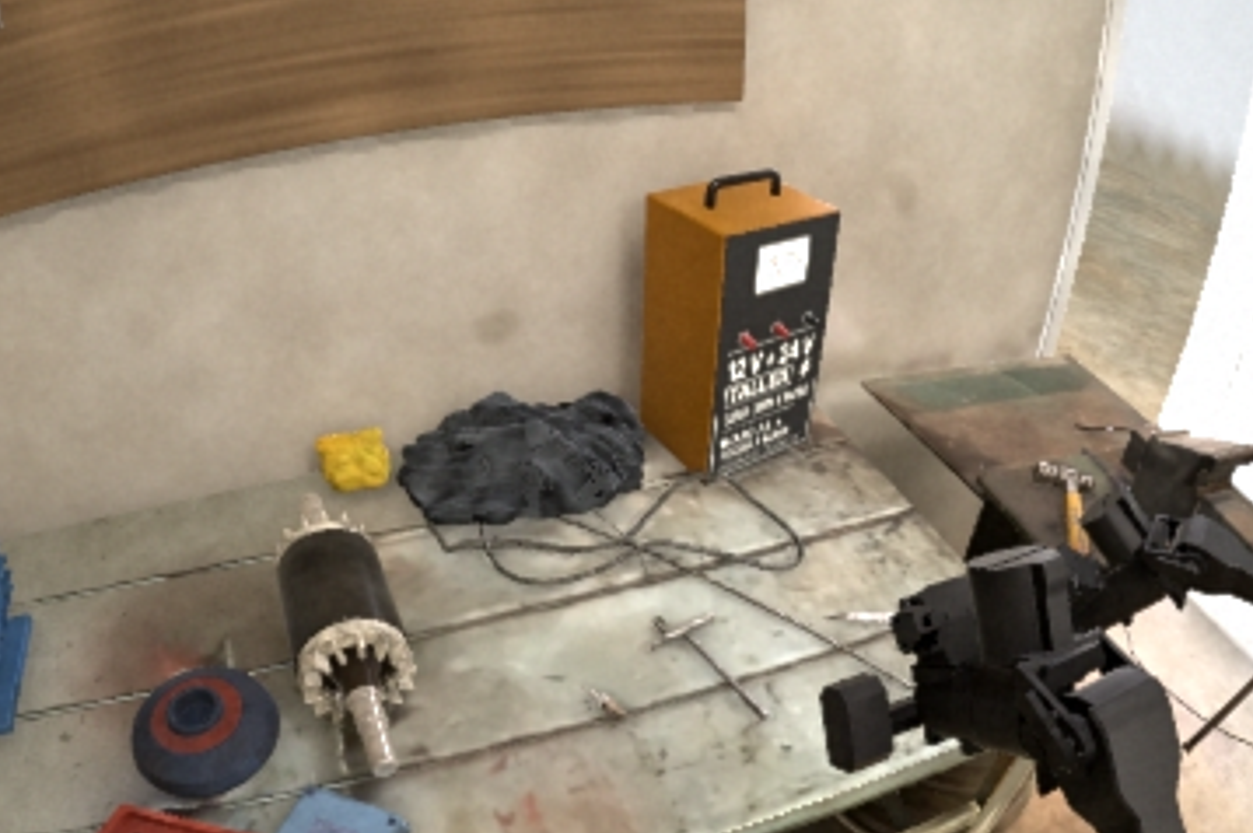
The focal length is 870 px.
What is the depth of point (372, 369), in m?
1.30
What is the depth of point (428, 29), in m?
1.00
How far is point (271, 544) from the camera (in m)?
1.24
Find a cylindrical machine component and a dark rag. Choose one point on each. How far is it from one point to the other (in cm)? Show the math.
Cylindrical machine component: pixel (320, 610), depth ≈ 93.8 cm
Dark rag: pixel (498, 474), depth ≈ 124.9 cm
Offset in the image plane ≈ 25.0 cm
Depth offset = 124.9 − 93.8 = 31.1 cm
Distance = √(offset in the image plane² + depth offset²) = √(25.0² + 31.1²) = 39.9 cm
